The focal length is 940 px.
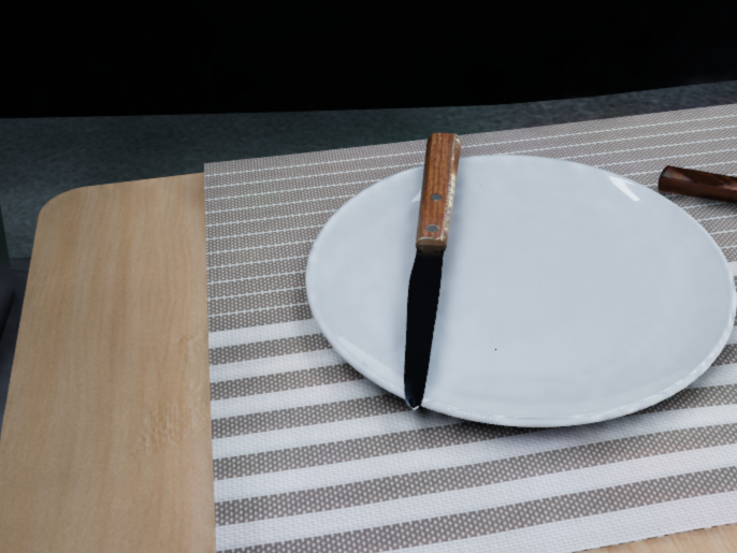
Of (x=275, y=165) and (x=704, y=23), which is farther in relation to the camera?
(x=704, y=23)

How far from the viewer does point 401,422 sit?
398mm

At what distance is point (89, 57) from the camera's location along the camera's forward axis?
1.430 meters

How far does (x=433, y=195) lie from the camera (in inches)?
18.94

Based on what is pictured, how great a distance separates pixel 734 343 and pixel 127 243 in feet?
1.026

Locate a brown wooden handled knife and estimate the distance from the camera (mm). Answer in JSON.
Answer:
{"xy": [417, 358], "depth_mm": 399}

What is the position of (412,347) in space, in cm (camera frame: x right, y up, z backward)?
(1.9, -3.1, -40.4)

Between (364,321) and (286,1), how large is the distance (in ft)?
3.375

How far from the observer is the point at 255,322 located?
1.479 feet

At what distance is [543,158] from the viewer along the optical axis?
525 mm

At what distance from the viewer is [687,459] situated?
0.378 metres

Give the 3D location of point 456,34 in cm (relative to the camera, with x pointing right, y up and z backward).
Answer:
(13.1, 36.2, -139.9)

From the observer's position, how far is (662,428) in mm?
390

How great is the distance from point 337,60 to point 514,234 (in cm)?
99.2

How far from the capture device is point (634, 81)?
147.9cm

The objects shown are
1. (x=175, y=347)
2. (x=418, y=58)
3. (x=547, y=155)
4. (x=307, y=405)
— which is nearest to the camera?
(x=307, y=405)

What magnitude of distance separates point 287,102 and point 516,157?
99.2 centimetres

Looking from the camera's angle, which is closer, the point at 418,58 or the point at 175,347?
the point at 175,347
